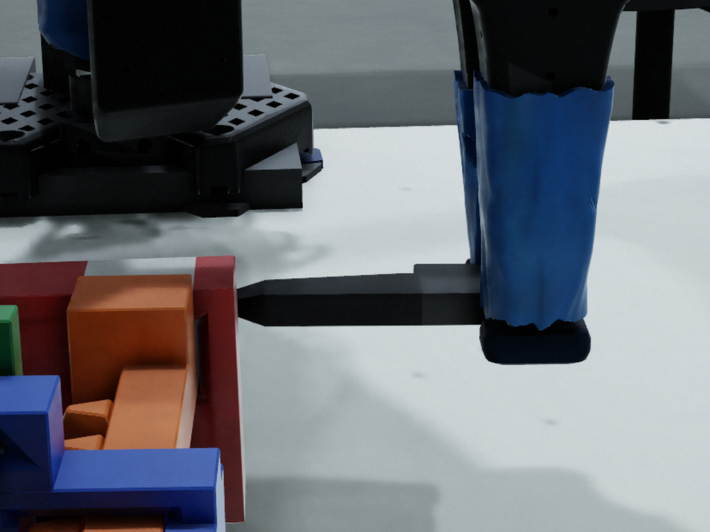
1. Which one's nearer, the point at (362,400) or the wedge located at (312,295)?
The wedge located at (312,295)
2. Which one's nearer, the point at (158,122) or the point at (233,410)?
The point at (233,410)
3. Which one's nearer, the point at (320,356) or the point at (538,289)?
The point at (538,289)
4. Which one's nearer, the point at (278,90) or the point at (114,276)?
The point at (114,276)
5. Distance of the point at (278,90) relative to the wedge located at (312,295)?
About 23.6 cm
